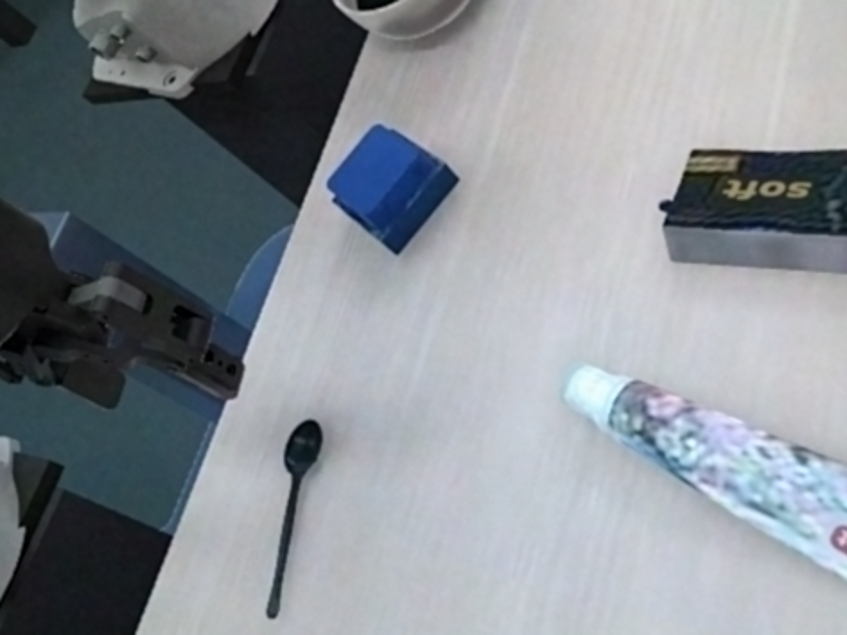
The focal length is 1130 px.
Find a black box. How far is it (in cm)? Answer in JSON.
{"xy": [776, 228], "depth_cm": 55.8}
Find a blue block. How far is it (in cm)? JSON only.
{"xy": [406, 187], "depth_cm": 71.3}
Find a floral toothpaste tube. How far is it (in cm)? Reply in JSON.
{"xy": [826, 494], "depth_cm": 49.3}
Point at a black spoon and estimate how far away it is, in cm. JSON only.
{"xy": [311, 433], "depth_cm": 69.2}
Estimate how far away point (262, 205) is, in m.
2.024
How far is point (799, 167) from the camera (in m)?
0.568
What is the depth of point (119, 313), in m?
0.489
